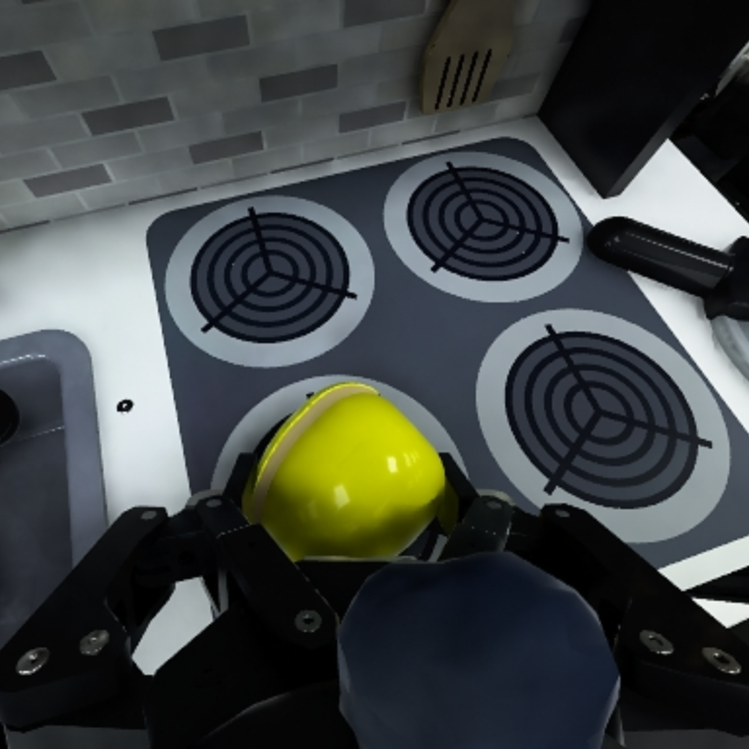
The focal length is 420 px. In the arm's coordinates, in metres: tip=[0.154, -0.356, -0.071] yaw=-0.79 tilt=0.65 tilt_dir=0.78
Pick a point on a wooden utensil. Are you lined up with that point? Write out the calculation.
Wooden utensil: at (453, 53)
Spot straight below the gripper: (341, 472)
Gap right in the picture: about 0.062 m
Gap up in the picture: about 0.209 m
Picture right, in the arm's axes = (cos(yaw), sin(yaw)) = (cos(-0.79), sin(-0.79)) = (0.704, -0.710)
Picture up, in the arm's axes = (-sin(yaw), cos(yaw)) = (0.710, 0.704)
Move = gap right * picture right + gap up * picture up = 0.062 * (0.704, -0.710) + 0.209 * (0.710, 0.704) = (0.192, 0.103) m
New position = tip + move = (0.154, -0.356) + (0.192, 0.103) = (0.346, -0.253) m
Distance to move = sqrt(0.192^2 + 0.103^2) = 0.218 m
Lined up (within 0.02 m)? 0.218 >= 0.02, so no
